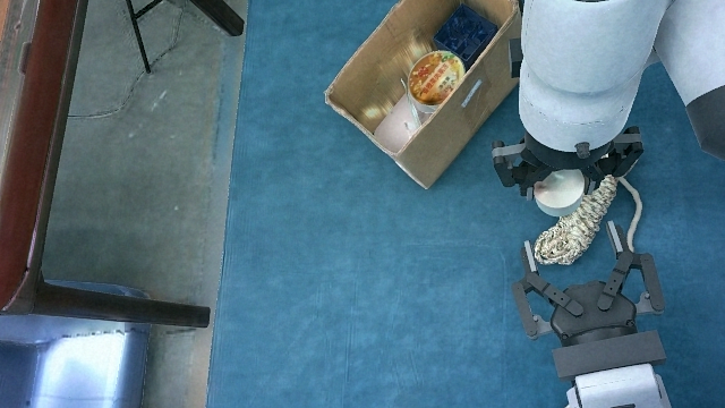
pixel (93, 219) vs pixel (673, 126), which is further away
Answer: Pixel (93, 219) is more distant.
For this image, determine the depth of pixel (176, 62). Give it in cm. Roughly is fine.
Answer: Estimated at 206 centimetres.
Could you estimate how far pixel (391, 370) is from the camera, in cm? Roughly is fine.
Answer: The depth is 83 centimetres.
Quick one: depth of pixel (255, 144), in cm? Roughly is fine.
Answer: 98 centimetres from the camera.
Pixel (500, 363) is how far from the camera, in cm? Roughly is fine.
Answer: Roughly 79 centimetres from the viewpoint.
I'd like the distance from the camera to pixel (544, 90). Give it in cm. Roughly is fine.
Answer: Looks like 45 centimetres.
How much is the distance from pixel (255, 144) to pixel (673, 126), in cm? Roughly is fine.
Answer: I get 60 centimetres.
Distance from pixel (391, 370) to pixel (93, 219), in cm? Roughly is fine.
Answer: Around 151 centimetres.
